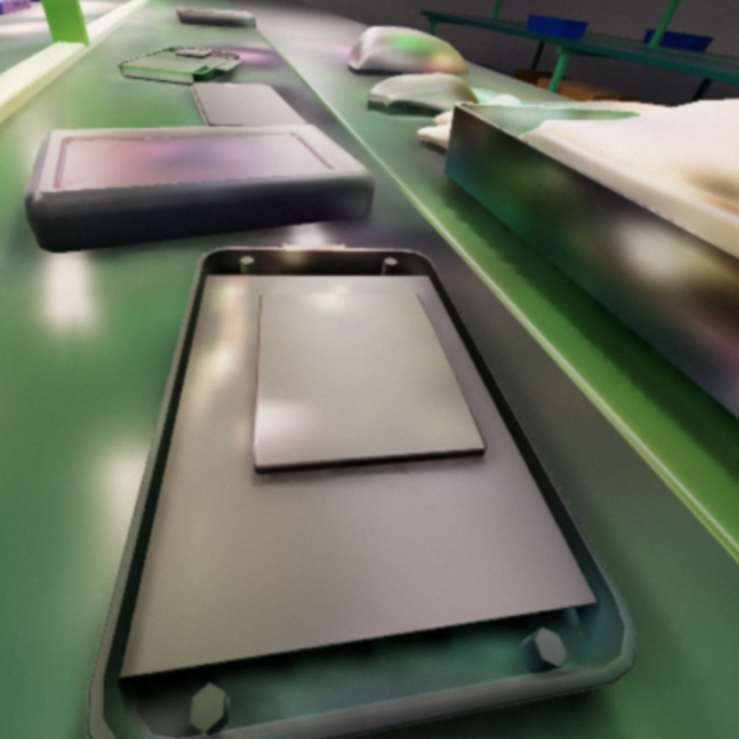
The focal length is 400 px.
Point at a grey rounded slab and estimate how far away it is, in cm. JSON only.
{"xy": [68, 201], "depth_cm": 20.1}
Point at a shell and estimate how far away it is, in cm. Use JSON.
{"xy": [401, 481], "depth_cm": 11.8}
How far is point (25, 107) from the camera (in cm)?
39.6
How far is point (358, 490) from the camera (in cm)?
11.4
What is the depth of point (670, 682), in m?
0.100
